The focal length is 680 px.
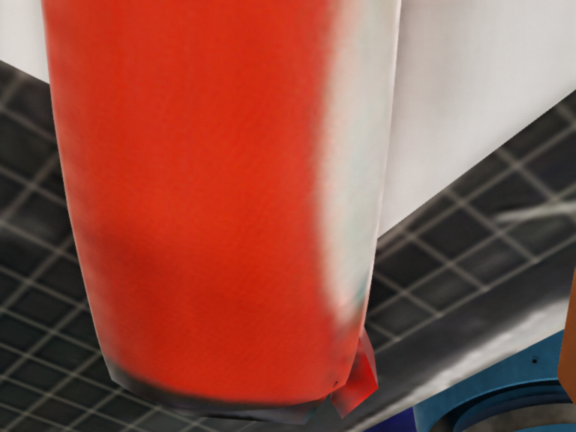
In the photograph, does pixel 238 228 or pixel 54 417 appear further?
pixel 54 417

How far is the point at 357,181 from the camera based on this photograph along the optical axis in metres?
0.080

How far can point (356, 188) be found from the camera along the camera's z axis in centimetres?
8.0

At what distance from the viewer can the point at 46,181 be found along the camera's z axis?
9.9 centimetres

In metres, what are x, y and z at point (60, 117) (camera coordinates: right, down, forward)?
(-0.025, -0.011, 0.074)

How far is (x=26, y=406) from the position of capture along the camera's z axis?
14.3cm

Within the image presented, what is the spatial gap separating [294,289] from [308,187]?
0.017 m

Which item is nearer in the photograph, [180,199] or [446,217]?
[180,199]

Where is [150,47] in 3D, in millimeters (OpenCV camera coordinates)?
(-13, -16, 64)

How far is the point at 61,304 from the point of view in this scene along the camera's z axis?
0.390 feet

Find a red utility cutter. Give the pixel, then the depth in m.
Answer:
[268, 270], 0.085 m

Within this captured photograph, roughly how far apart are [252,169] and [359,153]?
1.2 cm

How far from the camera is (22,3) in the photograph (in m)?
0.079

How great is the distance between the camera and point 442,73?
8.7cm

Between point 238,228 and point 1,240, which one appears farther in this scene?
point 1,240

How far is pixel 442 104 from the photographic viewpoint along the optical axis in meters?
0.090
